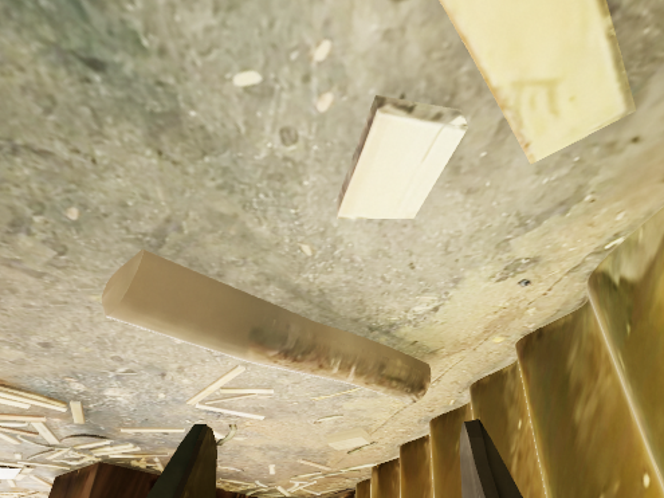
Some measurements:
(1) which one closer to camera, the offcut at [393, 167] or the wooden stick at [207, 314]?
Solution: The offcut.
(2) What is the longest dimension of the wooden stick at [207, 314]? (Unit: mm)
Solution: Roughly 207mm.
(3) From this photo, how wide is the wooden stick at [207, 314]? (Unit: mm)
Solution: Roughly 35mm.
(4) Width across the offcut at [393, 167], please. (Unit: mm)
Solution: Roughly 35mm.
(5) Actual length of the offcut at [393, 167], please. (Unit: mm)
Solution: Roughly 49mm.
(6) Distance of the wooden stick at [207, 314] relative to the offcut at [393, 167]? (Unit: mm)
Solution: Roughly 117mm.
